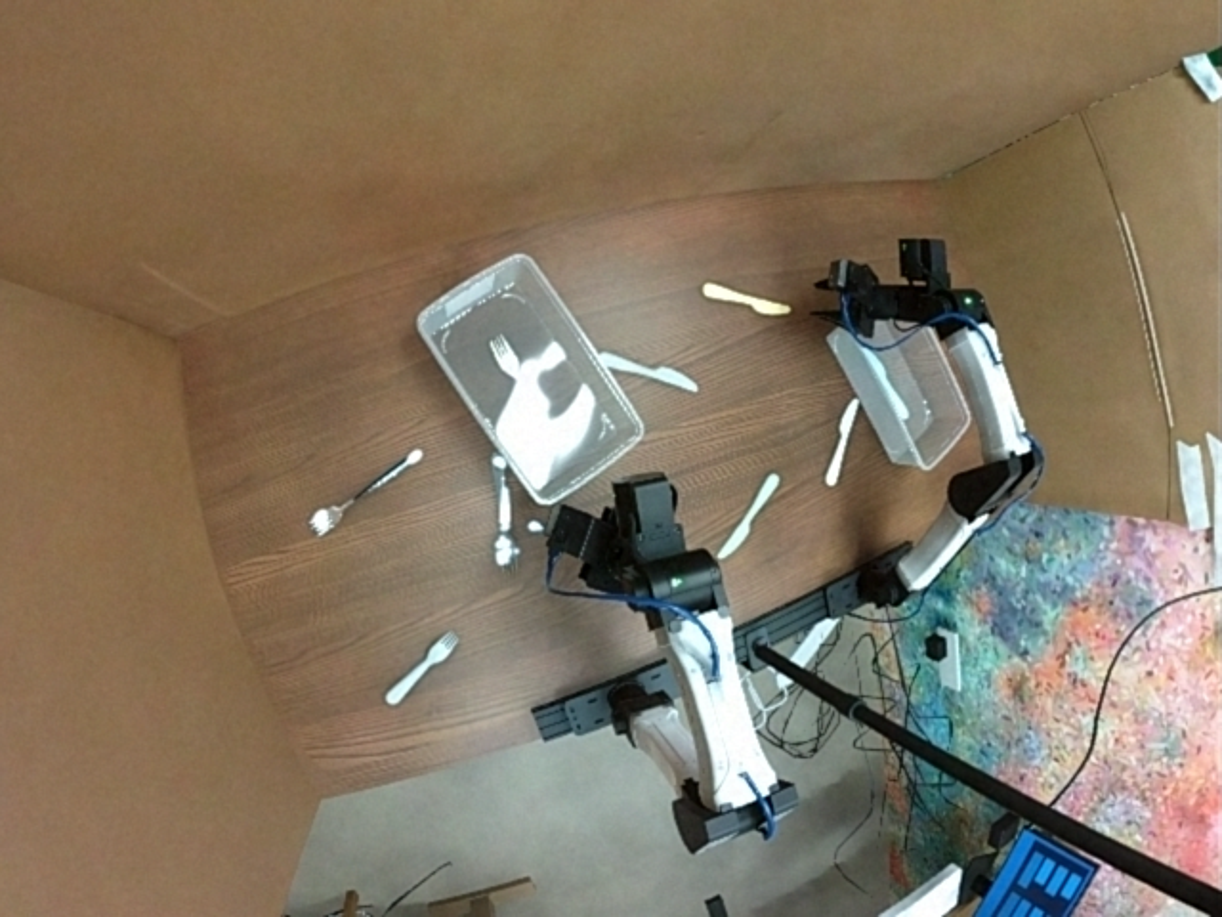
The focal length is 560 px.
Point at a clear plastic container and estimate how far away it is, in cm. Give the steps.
Position in the image: (476, 371)
Opposite edges: (466, 281), (596, 473)
Size in pixels = √((596 − 466)² + (473 − 281)²) = 232 px
True size ≈ 32.2 cm
Distance = focal length × true size ÷ size in pixels = 560 × 32.2 ÷ 232 = 77.7 cm
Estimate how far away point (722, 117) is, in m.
0.611
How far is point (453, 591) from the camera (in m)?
0.809
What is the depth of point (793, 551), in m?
0.957
